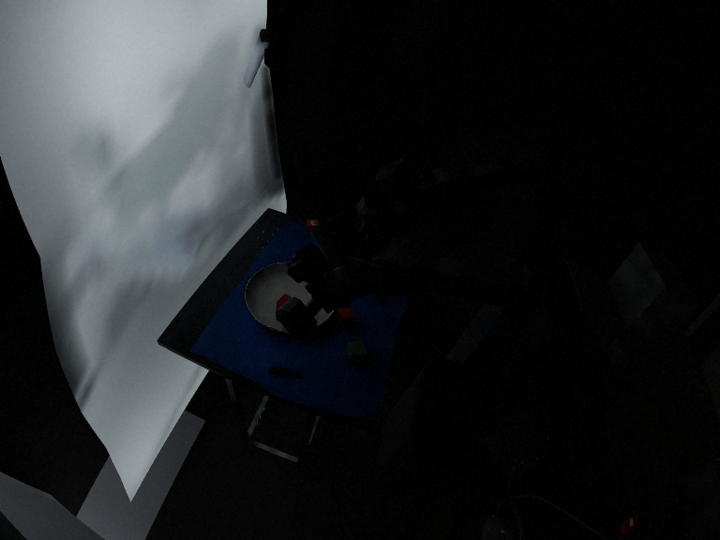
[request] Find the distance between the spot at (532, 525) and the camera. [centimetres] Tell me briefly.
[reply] Roughly 66 centimeters.
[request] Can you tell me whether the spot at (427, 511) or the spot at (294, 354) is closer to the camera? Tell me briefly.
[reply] The spot at (294, 354) is closest.
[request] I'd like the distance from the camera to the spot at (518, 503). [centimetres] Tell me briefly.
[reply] The spot at (518, 503) sits about 71 centimeters away.
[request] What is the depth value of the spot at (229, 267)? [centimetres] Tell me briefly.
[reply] Somewhere near 76 centimeters.
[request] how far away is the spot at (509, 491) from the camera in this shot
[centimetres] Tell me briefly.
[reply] I'd say 70 centimeters.
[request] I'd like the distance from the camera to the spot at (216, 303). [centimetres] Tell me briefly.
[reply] It's 68 centimeters away.
